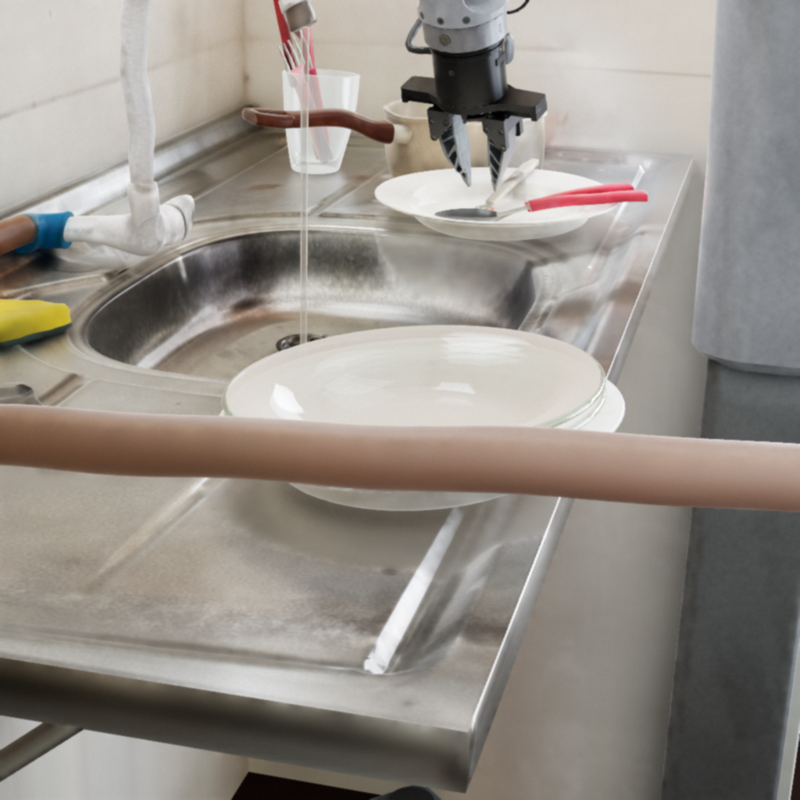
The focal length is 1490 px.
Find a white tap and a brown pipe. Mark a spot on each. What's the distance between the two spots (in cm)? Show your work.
White tap: at (144, 237), depth ≈ 124.0 cm
Brown pipe: at (214, 442), depth ≈ 58.2 cm
Offset in the image plane ≈ 20.7 cm
Depth offset = 124.0 − 58.2 = 65.8 cm
Total distance = √(offset in the image plane² + depth offset²) = √(20.7² + 65.8²) = 69.0 cm
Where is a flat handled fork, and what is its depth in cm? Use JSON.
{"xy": [506, 188], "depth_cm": 147.0}
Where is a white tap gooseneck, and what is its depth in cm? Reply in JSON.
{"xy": [137, 19], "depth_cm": 117.7}
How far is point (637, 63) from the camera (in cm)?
170.6
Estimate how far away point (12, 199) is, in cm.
129.8
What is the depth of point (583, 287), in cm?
124.9
